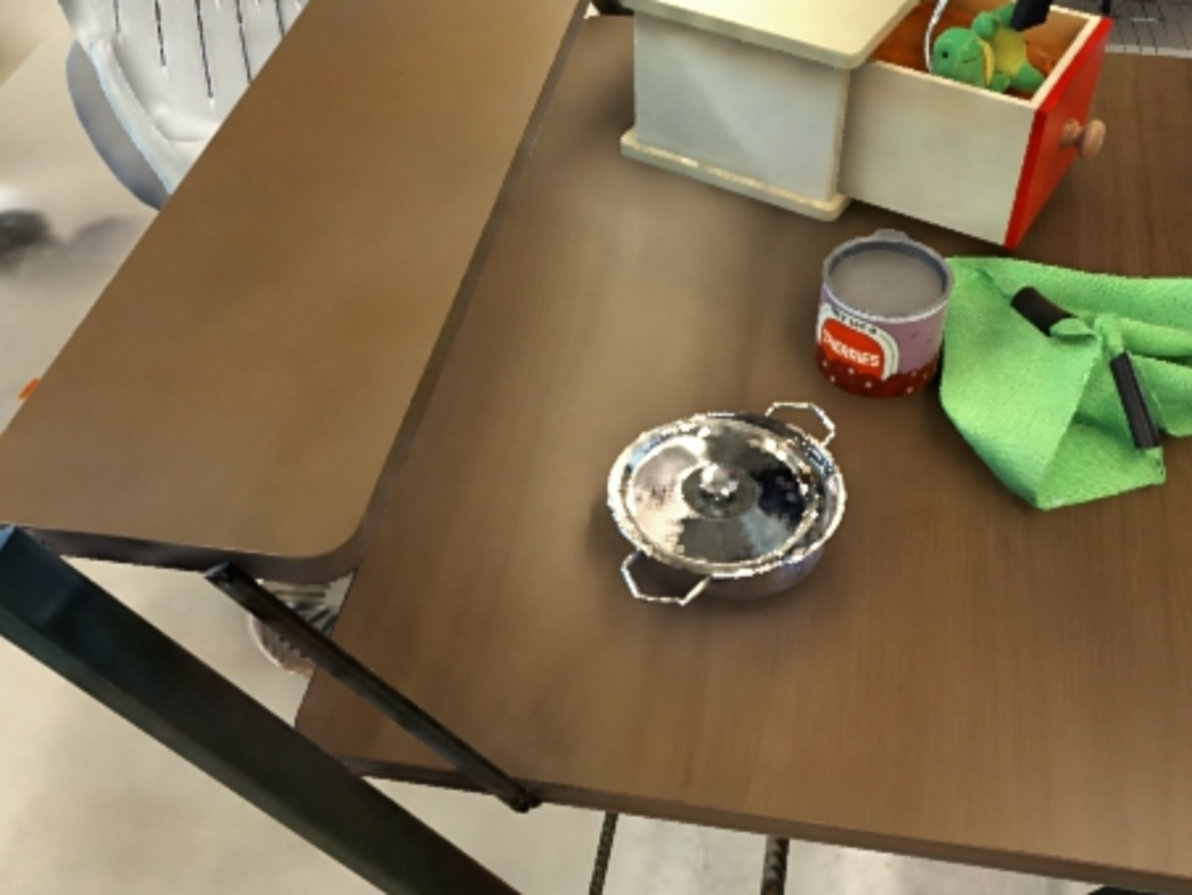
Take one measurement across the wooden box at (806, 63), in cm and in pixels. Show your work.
Actual size ≈ 27.4 cm
Edge pixels: (634, 22), (1101, 134)
Size in the image = √((1101 − 634)² + (134 − 22)²) = 480 px
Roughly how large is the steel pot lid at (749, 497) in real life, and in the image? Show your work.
Actual size ≈ 9.8 cm
Edge pixels: (607, 497), (826, 497)
Size in the image = 826 − 607 = 219 px
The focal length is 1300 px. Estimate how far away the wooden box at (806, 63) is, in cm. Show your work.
Distance from the camera = focal length × actual size / size in the image = 1300 × 27.4 / 480 = 74.2 cm
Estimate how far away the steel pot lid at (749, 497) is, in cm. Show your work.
Distance from the camera = focal length × actual size / size in the image = 1300 × 9.8 / 219 = 58.2 cm
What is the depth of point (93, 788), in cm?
130.4
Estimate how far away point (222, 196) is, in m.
0.58
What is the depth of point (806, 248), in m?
0.76
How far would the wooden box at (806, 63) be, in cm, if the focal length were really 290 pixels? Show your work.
Distance from the camera = focal length × actual size / size in the image = 290 × 27.4 / 480 = 16.6 cm
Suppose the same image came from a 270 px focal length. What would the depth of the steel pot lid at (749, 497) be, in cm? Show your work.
Distance from the camera = focal length × actual size / size in the image = 270 × 9.8 / 219 = 12.1 cm
